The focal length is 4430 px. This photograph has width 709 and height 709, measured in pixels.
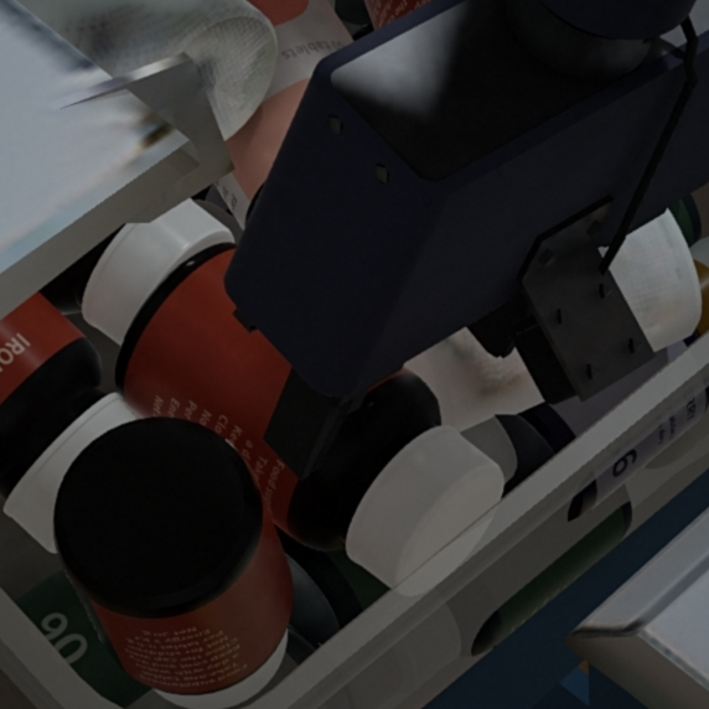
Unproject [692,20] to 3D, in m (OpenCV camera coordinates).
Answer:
(0.084, -0.083, 1.097)

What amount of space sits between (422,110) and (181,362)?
24.0 cm

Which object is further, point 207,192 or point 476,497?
point 207,192

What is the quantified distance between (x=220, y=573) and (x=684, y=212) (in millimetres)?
294

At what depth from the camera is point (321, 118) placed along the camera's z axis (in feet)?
3.448

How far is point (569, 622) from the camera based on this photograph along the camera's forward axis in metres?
1.461

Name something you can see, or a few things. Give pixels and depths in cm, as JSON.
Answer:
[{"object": "red label bottle", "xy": [162, 614], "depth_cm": 122.1}]

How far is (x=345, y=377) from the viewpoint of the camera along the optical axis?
1.094m

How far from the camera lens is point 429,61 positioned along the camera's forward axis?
106.4cm

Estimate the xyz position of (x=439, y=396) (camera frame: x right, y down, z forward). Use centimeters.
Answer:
(2.5, 1.2, 129.3)

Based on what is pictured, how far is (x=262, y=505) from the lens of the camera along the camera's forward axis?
48.54 inches

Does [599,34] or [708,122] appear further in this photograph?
[708,122]

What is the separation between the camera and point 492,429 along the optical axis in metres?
1.334

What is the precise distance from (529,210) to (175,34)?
219 millimetres

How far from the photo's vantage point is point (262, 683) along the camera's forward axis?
1315 mm

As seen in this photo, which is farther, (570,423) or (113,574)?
(570,423)

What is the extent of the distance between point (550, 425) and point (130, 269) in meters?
0.137

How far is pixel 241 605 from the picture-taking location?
1.240 meters
